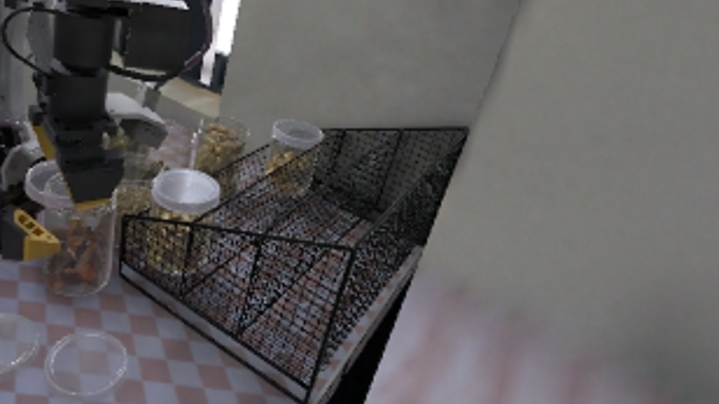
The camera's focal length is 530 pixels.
Input: I want to know how far the black wire rack located at [260, 246] is from the camera. Round it. Tell me briefly.
Output: 0.54 m from the camera.
Input: I want to know how far the surface at [176, 325] is from the camera. Round it. Tell me briefly.
Output: Approximately 0.62 m.
Input: So how far is the black wire rack located at [260, 246] from the surface at [176, 325]? Round it. Tell me briefly.
Output: Around 0.18 m, point to point.
